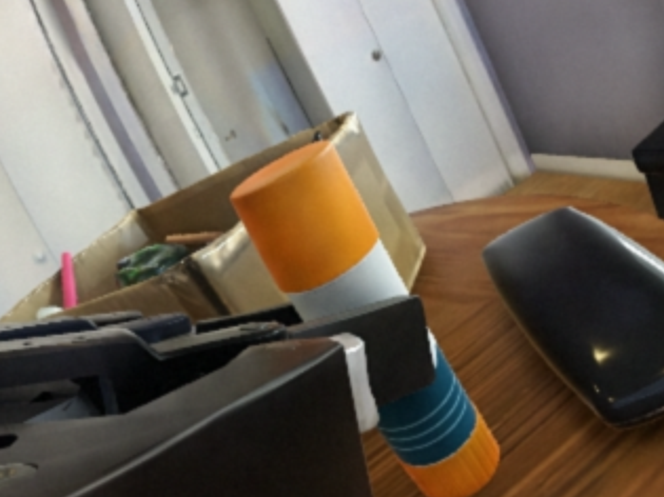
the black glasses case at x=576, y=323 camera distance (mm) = 185
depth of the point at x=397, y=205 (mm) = 361
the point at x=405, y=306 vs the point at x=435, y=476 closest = point at x=405, y=306
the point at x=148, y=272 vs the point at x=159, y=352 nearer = point at x=159, y=352
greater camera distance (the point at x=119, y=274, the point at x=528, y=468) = point at x=119, y=274
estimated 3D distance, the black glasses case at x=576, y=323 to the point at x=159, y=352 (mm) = 151
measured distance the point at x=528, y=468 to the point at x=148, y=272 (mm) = 240
